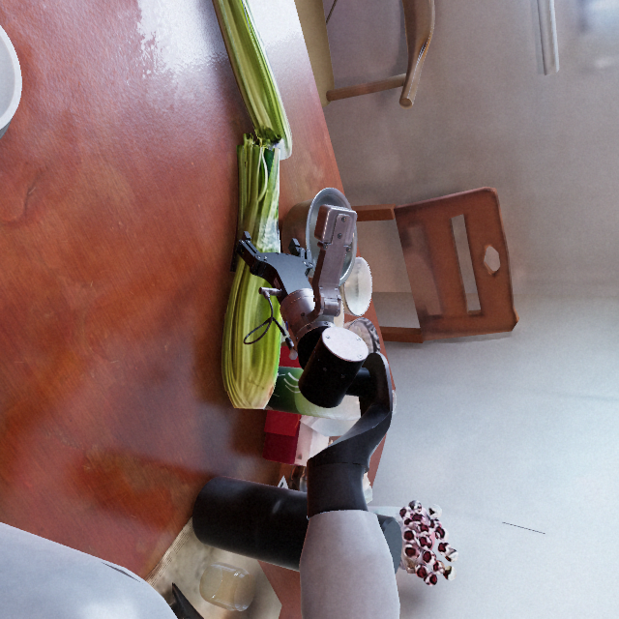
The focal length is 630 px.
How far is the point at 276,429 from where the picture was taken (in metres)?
1.015

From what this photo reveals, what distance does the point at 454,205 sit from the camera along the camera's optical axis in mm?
1667

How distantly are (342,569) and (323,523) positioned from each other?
47 mm

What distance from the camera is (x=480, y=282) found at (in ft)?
5.827

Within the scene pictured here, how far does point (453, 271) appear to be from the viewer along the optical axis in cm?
177.7

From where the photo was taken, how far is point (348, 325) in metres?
1.148

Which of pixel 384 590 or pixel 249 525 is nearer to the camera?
pixel 384 590

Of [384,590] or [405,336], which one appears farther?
[405,336]

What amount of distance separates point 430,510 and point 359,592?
609 mm

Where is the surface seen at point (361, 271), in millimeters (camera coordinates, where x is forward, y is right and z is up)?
(1197, 99, 73)

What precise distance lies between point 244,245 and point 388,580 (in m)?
0.469

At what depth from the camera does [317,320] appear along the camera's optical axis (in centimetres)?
75.0

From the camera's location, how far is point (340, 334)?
2.361 feet

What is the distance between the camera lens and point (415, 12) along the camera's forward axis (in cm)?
162.1

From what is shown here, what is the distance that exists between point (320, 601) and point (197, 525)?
34.0 cm

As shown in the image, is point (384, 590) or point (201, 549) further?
point (201, 549)

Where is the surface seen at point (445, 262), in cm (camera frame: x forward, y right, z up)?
(176.7, 38.4, 13.3)
